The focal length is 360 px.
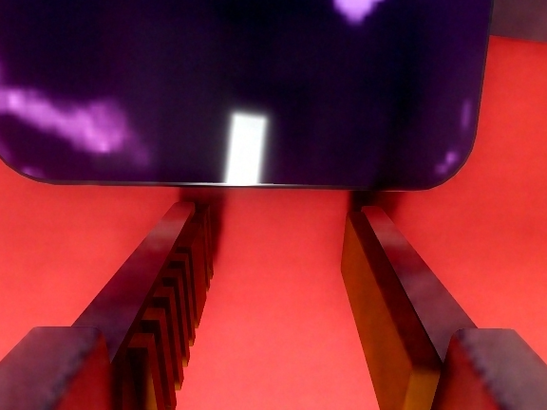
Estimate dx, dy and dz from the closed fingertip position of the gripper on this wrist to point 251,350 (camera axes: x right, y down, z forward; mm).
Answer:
(-6, 27, 11)

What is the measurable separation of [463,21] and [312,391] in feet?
0.278

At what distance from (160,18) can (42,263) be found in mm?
56

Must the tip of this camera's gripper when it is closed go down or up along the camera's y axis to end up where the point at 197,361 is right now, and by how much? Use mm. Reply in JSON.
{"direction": "down", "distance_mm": 30}

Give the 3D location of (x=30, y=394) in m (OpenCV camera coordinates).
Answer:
(-0.018, 0.014, 0.027)

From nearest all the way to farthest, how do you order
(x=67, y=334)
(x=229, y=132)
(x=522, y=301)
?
(x=67, y=334), (x=229, y=132), (x=522, y=301)

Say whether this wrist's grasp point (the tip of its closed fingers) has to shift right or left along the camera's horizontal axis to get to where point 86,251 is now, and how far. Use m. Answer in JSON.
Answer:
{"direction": "left", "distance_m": 0.040}

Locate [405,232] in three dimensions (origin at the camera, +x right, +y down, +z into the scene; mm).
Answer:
(28, 6, 75)

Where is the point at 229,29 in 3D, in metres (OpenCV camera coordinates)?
(-0.007, -0.027, 0.055)

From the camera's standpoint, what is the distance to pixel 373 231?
62 mm

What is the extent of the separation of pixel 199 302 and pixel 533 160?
2.78 inches

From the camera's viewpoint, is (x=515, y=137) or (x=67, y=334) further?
(x=515, y=137)

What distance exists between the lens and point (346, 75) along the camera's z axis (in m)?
0.056

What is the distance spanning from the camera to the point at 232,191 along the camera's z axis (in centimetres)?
7.2

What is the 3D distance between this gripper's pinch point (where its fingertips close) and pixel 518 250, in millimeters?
53

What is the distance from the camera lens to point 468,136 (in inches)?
2.30

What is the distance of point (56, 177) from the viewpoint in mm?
60

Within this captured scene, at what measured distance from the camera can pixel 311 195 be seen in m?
0.073

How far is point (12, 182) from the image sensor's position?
0.236 ft

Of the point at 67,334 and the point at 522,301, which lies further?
the point at 522,301

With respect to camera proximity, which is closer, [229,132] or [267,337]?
[229,132]

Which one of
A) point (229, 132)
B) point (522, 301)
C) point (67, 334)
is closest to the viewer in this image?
point (67, 334)

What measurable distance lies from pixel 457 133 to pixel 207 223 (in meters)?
0.047

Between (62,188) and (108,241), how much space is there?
0.013 m

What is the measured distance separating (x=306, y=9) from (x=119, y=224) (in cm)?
5.3

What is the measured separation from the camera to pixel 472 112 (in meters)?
0.058

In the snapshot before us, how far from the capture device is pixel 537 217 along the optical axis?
74mm
